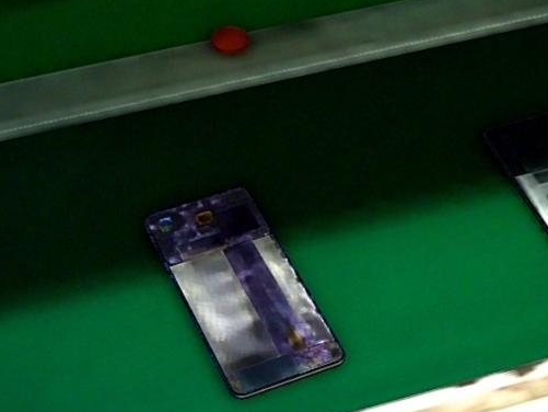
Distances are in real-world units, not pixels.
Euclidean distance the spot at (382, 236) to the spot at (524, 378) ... 15 cm
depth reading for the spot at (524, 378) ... 87 cm
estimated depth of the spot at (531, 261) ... 94 cm
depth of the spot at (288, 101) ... 105 cm
